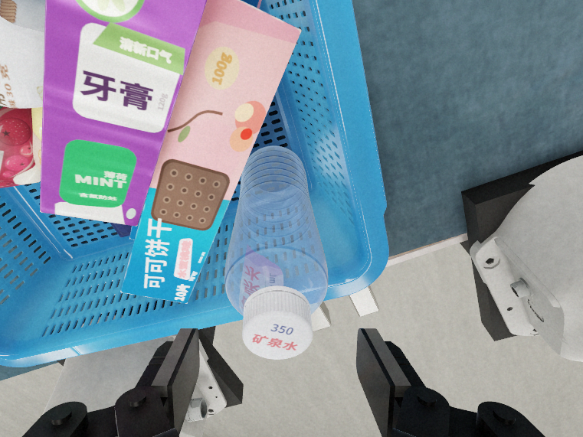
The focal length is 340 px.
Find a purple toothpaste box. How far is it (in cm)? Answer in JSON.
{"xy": [108, 95], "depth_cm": 15.5}
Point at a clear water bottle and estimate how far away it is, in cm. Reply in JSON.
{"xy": [278, 229], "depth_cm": 17.7}
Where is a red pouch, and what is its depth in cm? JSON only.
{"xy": [2, 157], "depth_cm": 21.8}
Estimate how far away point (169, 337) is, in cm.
38.3
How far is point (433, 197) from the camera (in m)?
0.33
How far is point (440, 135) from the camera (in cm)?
29.6
